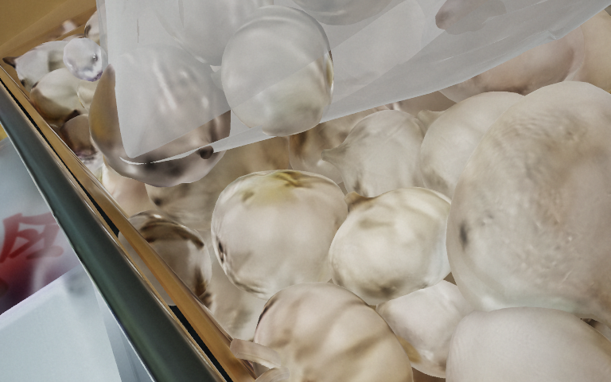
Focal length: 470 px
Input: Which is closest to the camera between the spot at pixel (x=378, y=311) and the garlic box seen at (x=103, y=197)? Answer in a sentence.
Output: In the depth comparison of the spot at pixel (x=378, y=311) and the garlic box seen at (x=103, y=197), the closer one is the spot at pixel (x=378, y=311).
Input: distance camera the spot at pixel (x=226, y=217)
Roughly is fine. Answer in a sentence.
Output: The range from the camera to the spot at pixel (x=226, y=217) is 19 centimeters.
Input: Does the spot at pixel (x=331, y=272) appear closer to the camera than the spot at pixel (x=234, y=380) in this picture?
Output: no
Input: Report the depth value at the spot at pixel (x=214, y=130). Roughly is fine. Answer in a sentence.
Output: Along the camera's viewing axis, the spot at pixel (x=214, y=130) is 20 centimeters out.
